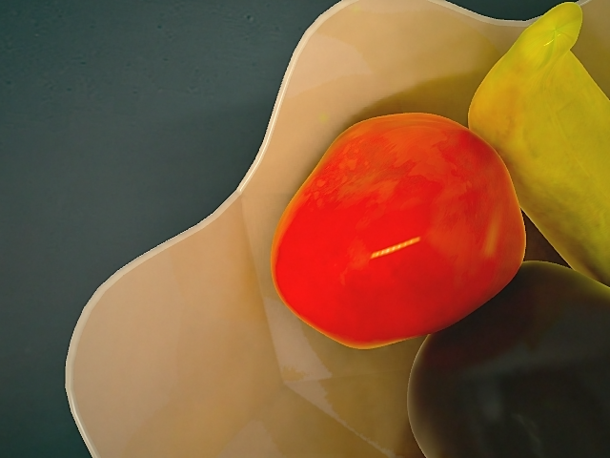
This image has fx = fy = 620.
distance camera the point at [249, 326]
Answer in meters. Just the number. -> 0.161
Let me know the depth of the point at [0, 433]. Answer in meters. Just the number. -> 0.199
Give me the range from the camera to the point at [434, 390]. Answer in meters. Just the number. -> 0.138
Estimate the camera's range to the point at [114, 405]. Answer in meters. Just the number. -> 0.136
